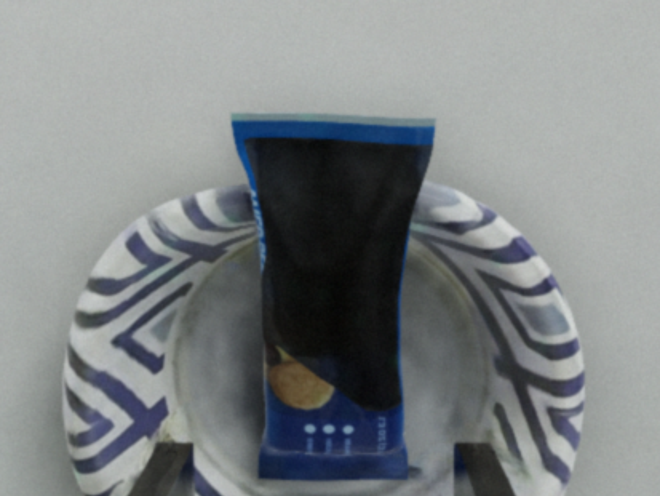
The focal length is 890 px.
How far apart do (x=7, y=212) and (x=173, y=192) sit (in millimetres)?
52

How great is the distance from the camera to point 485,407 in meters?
0.283

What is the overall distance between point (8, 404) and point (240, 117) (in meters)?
0.141

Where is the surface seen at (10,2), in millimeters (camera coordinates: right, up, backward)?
(-93, 71, -257)

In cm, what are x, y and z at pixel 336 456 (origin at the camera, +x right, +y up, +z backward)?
(0.2, -6.6, -29.0)

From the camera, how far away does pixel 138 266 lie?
0.241 metres

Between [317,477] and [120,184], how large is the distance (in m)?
0.114

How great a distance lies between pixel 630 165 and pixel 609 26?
4.2 cm

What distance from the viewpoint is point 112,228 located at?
277 mm

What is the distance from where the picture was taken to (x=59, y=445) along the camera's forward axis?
11.80 inches

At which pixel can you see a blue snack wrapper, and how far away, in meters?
(312, 295), 0.238 meters

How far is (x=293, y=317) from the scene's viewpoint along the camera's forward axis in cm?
24.3

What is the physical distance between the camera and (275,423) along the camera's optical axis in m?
0.272

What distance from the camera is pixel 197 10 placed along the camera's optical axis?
257 mm

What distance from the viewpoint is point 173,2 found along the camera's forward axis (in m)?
0.257
